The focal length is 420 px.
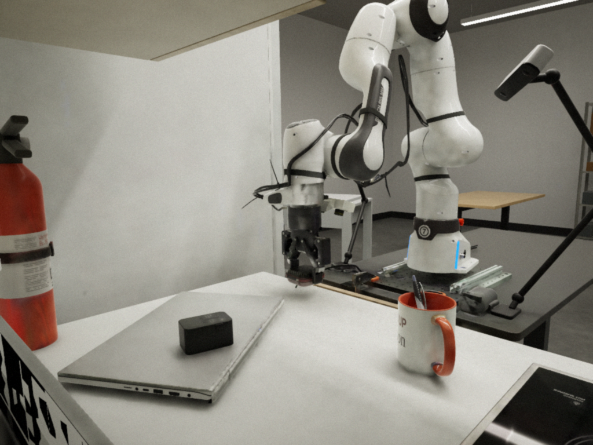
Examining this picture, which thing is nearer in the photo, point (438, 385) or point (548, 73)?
point (438, 385)

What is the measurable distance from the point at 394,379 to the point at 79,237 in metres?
0.673

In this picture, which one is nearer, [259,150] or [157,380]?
[157,380]

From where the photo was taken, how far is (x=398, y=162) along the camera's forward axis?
3.412ft

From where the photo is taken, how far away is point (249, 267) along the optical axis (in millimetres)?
1204

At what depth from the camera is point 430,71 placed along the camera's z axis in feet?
3.436

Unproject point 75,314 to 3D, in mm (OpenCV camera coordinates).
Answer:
(-460, 191, 876)

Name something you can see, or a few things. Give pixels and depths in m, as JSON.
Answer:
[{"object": "silver laptop", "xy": [160, 356], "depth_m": 0.618}, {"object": "black block", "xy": [193, 332], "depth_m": 0.618}, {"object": "white mug", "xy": [418, 352], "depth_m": 0.596}, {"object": "pen", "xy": [419, 304], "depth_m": 0.641}]

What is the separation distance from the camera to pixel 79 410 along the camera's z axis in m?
0.352

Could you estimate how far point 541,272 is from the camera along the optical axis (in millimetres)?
928

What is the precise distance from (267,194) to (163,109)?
325 millimetres

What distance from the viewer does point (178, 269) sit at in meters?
1.038

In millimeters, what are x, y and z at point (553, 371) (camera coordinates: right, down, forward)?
(363, 210, 594)

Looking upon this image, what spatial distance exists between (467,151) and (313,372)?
27.18 inches

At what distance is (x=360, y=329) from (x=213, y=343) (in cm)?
27.0

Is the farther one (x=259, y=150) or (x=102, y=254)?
(x=259, y=150)

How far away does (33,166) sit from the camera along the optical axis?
79.5cm

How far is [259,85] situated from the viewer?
45.74 inches
